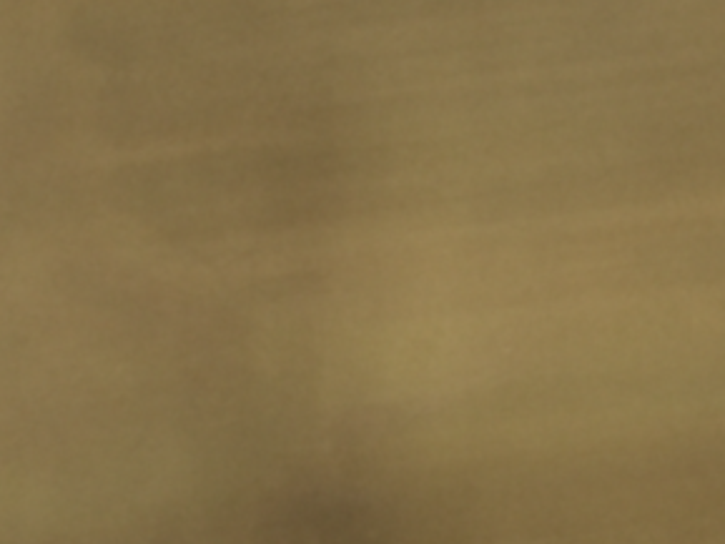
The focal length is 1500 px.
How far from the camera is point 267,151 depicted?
0.822 feet

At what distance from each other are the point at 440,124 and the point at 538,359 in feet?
0.139

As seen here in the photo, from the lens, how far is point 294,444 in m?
0.242

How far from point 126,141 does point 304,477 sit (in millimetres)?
63

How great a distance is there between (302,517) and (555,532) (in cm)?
4.0

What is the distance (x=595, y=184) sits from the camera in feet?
0.808

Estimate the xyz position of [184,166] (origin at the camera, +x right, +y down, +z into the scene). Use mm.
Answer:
(-29, -17, 251)

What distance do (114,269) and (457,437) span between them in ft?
0.206

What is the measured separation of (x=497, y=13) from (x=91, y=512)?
0.106 metres

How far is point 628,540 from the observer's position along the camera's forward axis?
236 mm

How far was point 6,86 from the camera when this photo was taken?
0.255 m

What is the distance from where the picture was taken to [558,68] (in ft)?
0.820

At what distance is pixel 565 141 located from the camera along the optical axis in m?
0.248

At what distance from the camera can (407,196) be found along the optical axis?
0.813ft

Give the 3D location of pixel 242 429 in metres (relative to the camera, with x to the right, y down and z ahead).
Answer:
(-0.019, 0.025, 0.243)

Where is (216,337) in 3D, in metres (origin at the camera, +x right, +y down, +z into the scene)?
(-0.024, 0.011, 0.246)

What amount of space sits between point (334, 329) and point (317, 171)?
0.027 meters

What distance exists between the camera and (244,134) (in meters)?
0.251
